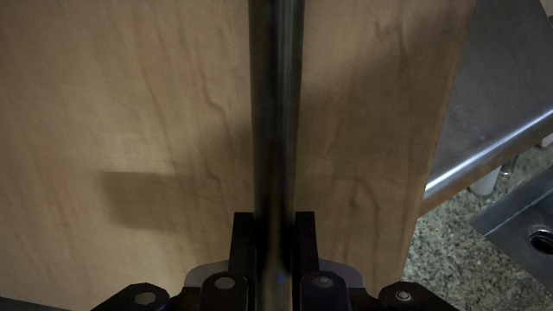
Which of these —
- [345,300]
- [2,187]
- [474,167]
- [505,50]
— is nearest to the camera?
[345,300]

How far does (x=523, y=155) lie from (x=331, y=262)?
69.65 inches

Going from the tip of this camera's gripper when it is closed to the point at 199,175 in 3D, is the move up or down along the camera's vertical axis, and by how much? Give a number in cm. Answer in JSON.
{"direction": "up", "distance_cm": 1.9}

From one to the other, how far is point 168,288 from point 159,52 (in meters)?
0.13

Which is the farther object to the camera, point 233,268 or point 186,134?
point 186,134

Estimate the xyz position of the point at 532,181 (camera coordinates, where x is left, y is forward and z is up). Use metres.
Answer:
(-0.740, 1.733, -0.076)

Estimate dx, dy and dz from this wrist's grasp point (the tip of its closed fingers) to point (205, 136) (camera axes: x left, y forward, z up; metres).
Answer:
(0.023, 0.003, 0.033)

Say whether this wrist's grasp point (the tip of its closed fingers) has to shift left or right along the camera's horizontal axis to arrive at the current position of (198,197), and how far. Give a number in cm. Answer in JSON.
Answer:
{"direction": "left", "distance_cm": 2.8}

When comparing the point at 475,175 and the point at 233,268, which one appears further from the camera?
the point at 475,175

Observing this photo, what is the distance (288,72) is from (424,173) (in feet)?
0.25

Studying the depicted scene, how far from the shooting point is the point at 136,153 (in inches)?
8.34

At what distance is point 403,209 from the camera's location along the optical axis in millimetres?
204

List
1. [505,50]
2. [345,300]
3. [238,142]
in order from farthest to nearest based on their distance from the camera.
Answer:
1. [505,50]
2. [238,142]
3. [345,300]

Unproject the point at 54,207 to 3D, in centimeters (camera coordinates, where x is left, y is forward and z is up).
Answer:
(9.1, 24.5, -2.1)

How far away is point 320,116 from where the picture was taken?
7.20 inches

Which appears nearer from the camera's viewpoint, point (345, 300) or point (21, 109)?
point (345, 300)

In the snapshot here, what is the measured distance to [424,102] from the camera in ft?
0.56

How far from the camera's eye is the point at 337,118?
0.598 ft

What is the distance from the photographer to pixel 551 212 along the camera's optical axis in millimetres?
1809

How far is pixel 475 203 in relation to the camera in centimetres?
164.9

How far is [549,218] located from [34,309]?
1.69 metres

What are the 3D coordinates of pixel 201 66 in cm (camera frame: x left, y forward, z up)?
(2.2, 17.9, 2.7)

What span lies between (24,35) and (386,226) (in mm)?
135

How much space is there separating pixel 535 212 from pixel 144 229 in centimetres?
177.9

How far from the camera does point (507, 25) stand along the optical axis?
654 mm

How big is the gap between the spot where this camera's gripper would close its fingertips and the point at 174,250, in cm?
6.9

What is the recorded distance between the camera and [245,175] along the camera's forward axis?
20.8 centimetres
